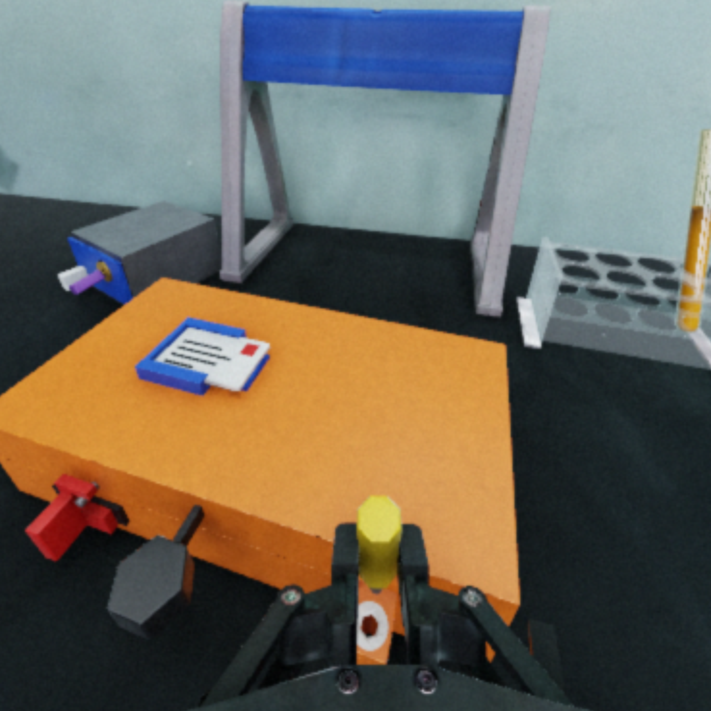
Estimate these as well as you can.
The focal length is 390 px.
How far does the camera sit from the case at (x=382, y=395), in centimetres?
The camera is 23.8cm from the case at (x=382, y=395).
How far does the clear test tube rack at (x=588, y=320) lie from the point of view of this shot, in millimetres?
It's roughly 327mm from the lens.
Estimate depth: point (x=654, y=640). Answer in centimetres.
22.7cm, roughly.
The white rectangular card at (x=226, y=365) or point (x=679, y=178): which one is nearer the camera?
The white rectangular card at (x=226, y=365) is closest.
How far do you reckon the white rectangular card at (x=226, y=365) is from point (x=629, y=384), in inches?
About 12.5in, straight-line.
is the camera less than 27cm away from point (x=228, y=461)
Yes
